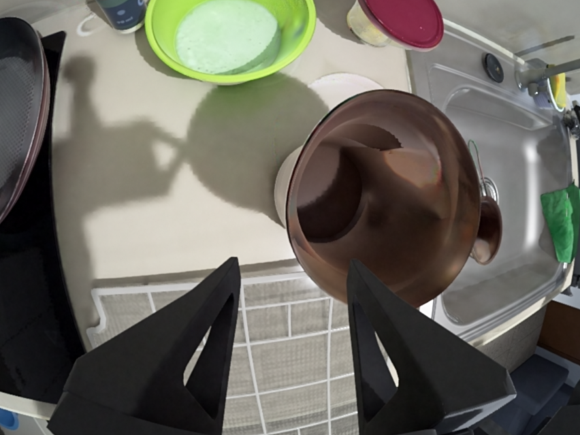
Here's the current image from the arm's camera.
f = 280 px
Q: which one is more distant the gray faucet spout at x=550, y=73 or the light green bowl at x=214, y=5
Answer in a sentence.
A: Depth comparison of the gray faucet spout at x=550, y=73 and the light green bowl at x=214, y=5: the farther is the gray faucet spout.
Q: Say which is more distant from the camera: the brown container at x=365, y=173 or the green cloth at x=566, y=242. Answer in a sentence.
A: In terms of distance to the camera, between the brown container at x=365, y=173 and the green cloth at x=566, y=242 the larger belongs to the green cloth.
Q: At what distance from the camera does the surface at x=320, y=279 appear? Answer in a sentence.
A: The depth of the surface at x=320, y=279 is 160mm.
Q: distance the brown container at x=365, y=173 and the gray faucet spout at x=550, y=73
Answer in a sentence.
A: A string stretched from the brown container at x=365, y=173 to the gray faucet spout at x=550, y=73 would measure 463mm.
